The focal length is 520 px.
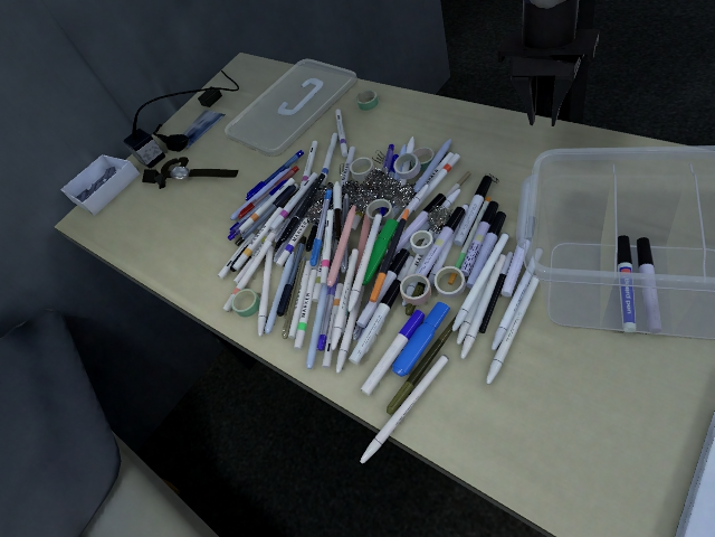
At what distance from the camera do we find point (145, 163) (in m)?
1.099

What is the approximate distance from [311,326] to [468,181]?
353 millimetres

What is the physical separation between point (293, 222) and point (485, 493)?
0.513 m

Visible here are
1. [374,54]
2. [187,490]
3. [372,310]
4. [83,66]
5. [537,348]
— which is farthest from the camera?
[374,54]

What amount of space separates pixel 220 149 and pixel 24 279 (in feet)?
1.720

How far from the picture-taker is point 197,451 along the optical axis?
1.549 metres

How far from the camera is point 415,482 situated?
1340 millimetres

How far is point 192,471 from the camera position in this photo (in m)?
1.516

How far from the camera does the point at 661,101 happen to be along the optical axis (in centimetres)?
187.0

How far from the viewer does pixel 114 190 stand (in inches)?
42.75

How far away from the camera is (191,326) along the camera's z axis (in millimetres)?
1588

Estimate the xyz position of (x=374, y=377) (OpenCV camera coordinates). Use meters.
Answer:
(0.023, 0.144, 0.687)

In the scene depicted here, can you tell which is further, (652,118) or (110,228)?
(652,118)

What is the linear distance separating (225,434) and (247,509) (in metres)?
0.236

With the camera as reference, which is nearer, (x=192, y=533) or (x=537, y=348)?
(x=537, y=348)

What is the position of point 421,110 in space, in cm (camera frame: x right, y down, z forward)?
(12.4, -30.4, 100.0)

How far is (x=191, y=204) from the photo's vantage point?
1015mm
